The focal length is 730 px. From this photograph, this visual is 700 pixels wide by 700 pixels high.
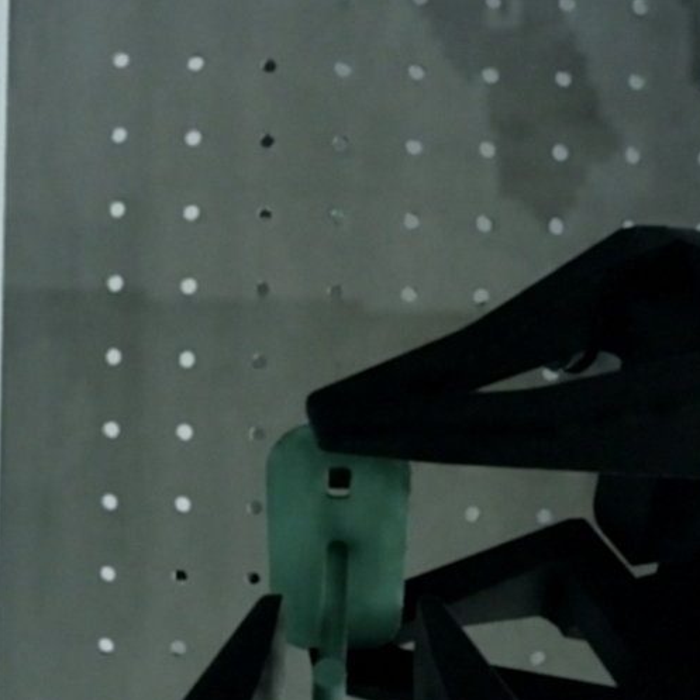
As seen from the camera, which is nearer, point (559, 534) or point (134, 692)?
point (559, 534)

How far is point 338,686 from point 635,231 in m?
0.103

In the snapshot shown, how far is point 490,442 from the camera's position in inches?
3.95

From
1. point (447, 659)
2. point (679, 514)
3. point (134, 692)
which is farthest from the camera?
point (134, 692)

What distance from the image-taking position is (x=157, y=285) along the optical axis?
26.2 centimetres

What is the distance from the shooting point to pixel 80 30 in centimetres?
26.5

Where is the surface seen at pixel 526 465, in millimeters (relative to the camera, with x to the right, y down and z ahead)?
(24, 16, 101)

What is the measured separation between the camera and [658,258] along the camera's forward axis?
133mm

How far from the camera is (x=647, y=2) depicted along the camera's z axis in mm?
268

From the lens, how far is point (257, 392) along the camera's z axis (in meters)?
0.261

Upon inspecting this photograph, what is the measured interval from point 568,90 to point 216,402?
0.166 m

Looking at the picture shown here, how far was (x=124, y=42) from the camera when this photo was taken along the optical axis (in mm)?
265

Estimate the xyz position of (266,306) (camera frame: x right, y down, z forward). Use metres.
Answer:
(-0.029, -0.015, 0.262)

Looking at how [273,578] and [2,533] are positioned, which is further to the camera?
[2,533]

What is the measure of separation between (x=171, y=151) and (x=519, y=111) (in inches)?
4.85

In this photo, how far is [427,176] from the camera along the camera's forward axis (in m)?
0.264

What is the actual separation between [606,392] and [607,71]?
204 mm
